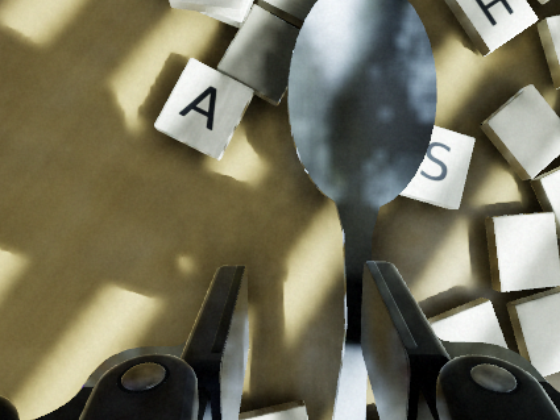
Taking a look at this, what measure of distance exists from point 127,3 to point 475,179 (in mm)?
105

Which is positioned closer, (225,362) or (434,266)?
(225,362)

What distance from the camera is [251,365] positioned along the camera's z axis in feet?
0.366

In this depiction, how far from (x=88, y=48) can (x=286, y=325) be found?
88mm

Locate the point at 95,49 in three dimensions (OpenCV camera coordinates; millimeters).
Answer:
(-47, -41, 111)

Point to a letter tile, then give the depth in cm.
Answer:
(521, 256), 11.5 cm

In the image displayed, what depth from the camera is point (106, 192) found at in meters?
0.110

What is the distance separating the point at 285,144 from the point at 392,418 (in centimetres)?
7.0

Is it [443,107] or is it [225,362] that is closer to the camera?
[225,362]

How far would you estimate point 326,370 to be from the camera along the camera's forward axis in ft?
0.372

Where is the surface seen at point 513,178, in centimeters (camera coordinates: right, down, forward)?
(6.6, -0.9, 12.1)

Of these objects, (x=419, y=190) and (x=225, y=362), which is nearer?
(x=225, y=362)

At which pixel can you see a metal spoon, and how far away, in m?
[376,107], 0.115 m

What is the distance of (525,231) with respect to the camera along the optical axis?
0.115 meters

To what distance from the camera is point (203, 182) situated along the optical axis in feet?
0.369

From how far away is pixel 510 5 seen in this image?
0.118 meters

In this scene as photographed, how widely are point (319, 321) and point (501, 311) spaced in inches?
2.00

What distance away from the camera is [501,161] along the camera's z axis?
0.121 m

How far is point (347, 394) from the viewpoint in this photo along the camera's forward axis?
98mm
